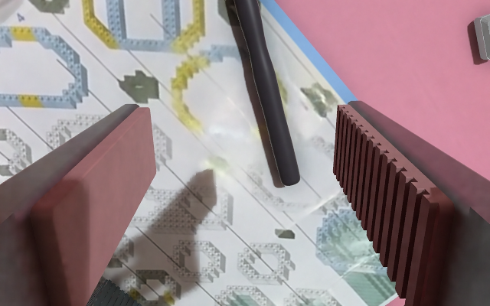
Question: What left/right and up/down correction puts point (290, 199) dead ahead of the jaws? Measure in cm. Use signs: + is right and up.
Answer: [2.5, -6.2]

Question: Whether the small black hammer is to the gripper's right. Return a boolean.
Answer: true

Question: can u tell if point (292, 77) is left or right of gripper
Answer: right

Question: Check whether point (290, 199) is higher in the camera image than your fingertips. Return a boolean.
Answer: false

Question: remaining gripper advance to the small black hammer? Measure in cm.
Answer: 7.8

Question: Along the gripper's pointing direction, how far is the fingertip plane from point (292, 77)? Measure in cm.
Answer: 8.9

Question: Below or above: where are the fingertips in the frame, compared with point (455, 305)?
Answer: above

